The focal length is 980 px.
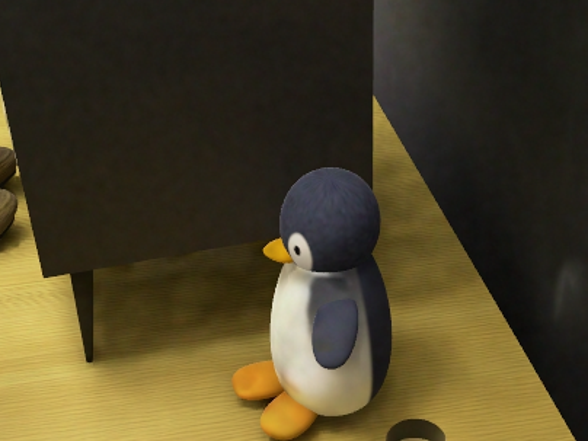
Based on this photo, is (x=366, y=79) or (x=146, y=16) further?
(x=366, y=79)

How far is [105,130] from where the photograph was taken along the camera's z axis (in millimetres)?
846

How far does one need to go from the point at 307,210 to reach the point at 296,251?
3.9 centimetres

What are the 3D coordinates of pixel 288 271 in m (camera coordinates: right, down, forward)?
(-0.004, 0.045, 0.864)

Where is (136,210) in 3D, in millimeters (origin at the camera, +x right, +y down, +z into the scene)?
(-143, -9, 896)

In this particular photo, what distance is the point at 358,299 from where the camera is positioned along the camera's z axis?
33.10 inches

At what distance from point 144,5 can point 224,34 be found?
0.071 meters

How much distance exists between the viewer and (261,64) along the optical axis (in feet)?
2.784

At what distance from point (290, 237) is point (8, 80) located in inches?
10.40

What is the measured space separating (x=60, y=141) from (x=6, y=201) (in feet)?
1.127

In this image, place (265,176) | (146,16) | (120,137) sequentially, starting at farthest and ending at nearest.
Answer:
(265,176) > (120,137) > (146,16)

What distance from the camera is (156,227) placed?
0.911 metres

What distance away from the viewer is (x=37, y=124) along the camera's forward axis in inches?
32.62

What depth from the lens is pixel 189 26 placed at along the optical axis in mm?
815

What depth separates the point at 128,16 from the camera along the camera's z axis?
79.8 centimetres

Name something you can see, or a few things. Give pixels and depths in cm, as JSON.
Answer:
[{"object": "toy penguin", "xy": [320, 284], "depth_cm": 83.9}]

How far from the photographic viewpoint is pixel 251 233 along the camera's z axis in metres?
0.940
